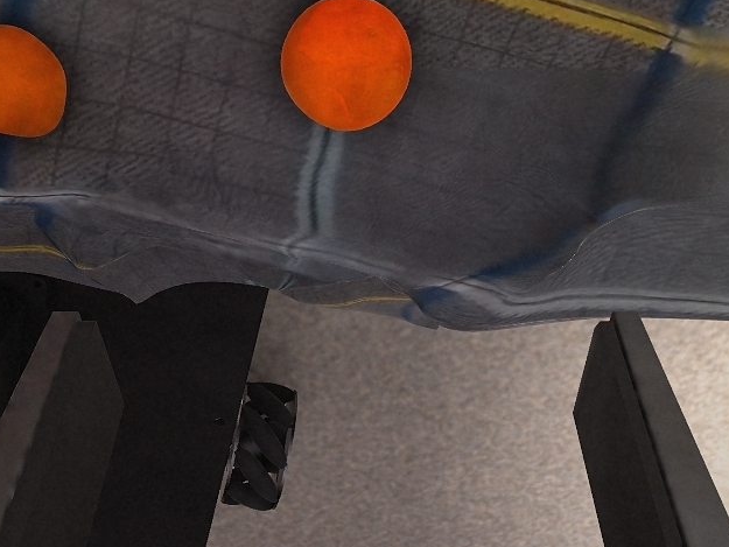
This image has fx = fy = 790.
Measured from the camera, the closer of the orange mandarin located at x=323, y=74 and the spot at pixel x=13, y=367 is the orange mandarin located at x=323, y=74.
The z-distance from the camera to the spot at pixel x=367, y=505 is 1232 mm.
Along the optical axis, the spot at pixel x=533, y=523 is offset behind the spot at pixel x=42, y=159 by 995 mm.
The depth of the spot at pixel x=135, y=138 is 279 mm.
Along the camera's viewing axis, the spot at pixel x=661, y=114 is 280 mm out.
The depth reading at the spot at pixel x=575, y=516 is 1263 mm.
